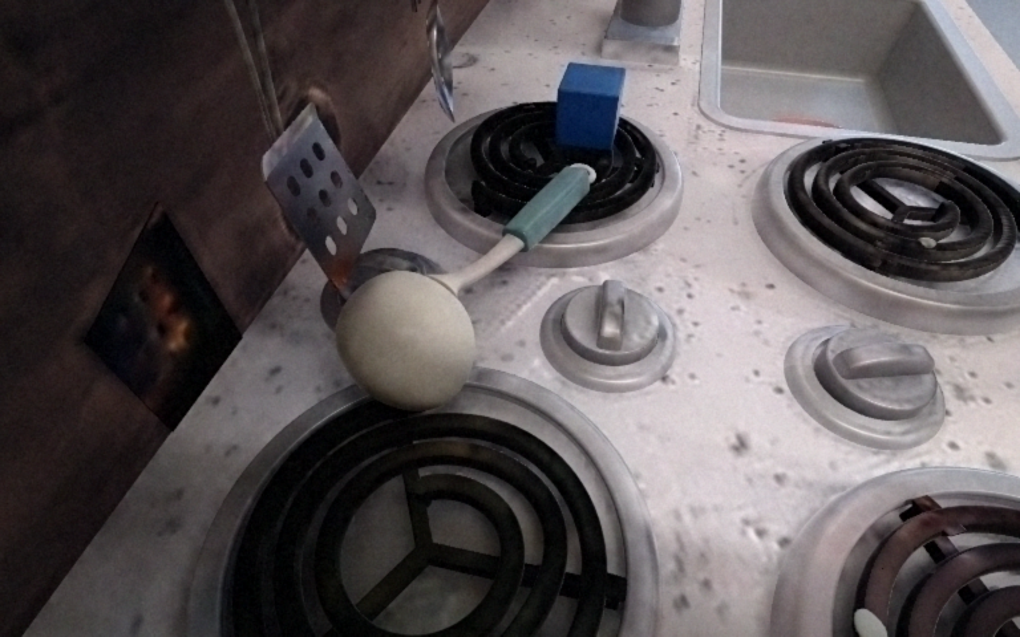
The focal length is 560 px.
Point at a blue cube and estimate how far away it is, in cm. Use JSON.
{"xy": [600, 97], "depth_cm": 26.3}
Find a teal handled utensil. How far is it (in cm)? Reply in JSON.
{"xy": [391, 352], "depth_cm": 16.2}
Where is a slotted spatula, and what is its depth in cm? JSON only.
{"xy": [303, 132], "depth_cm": 15.4}
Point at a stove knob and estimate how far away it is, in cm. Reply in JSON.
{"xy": [890, 374], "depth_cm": 19.8}
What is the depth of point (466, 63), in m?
0.40
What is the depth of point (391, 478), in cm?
17.3
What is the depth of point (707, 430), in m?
0.20
